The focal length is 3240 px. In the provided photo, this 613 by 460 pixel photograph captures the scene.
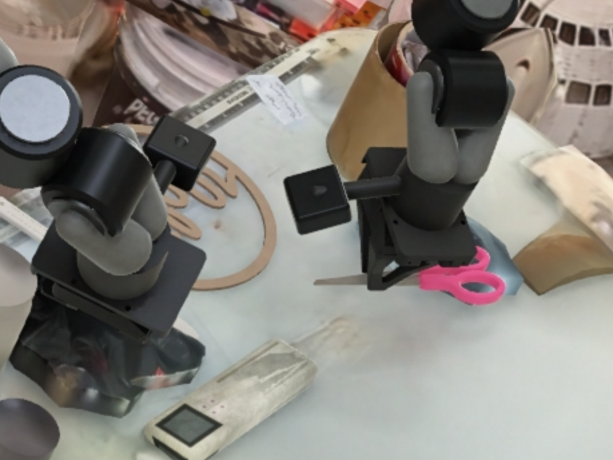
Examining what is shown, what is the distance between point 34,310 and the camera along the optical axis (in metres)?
2.365

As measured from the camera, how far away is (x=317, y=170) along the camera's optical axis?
2392mm

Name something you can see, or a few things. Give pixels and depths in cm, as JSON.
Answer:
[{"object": "remote control", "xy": [255, 400], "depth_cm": 239.2}, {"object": "dark cylinder", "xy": [4, 432], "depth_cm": 226.6}, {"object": "brown curved strip", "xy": [577, 261], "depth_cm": 267.2}]

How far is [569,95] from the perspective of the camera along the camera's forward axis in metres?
4.187

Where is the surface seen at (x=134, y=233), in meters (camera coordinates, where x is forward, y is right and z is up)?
(2.063, -0.110, -0.002)

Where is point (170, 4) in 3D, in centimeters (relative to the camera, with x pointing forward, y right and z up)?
(362.6, -15.3, 25.2)

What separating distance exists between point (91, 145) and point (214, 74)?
163.9 cm

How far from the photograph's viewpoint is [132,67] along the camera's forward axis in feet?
12.124

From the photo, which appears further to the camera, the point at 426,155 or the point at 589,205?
the point at 589,205

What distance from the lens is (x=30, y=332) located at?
2351 millimetres

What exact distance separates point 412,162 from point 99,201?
41.9cm

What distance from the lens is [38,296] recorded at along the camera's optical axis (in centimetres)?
237.5

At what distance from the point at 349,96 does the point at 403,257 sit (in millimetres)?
297

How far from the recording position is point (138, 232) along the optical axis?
2.067 metres

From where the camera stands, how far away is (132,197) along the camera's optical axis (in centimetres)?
203.3

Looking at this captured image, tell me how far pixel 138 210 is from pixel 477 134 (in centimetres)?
39.0

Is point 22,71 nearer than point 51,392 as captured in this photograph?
Yes

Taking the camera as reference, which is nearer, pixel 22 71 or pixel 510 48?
pixel 22 71
